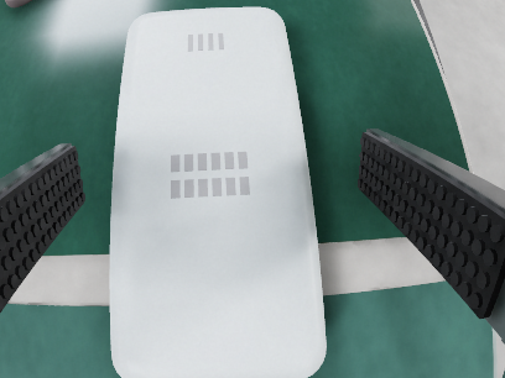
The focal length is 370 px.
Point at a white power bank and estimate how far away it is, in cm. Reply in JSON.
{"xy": [185, 251], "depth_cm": 11.0}
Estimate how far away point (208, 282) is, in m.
0.108
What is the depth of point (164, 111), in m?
0.123
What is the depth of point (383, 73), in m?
0.167
